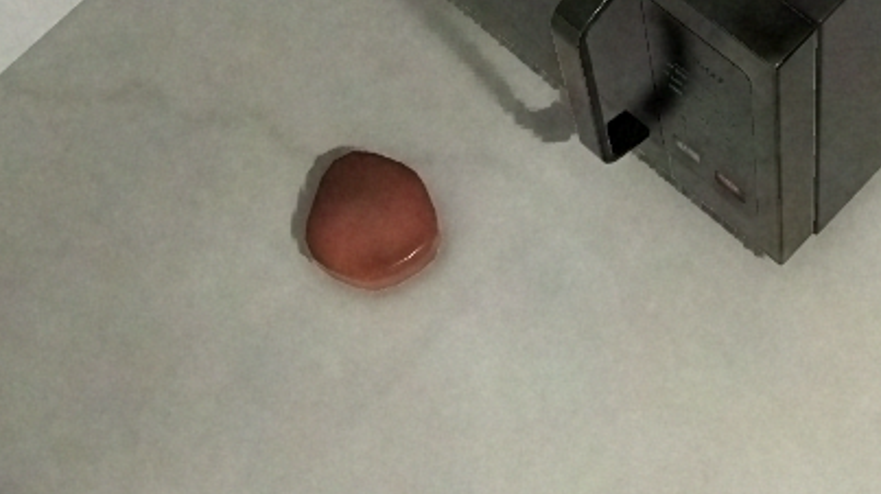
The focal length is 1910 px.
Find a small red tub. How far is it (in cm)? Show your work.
Pixel: (361, 197)
Edge pixels: (312, 202), (439, 245)
Size in the image = sqrt((439 - 312)^2 + (245 - 202)^2) = 134 px
Actual size: about 9.3 cm
Depth = focal length * actual size / size in the image = 1910 * 9.3 / 134 = 132.6 cm
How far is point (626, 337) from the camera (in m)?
1.28
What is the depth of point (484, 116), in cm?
137.1
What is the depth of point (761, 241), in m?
1.25
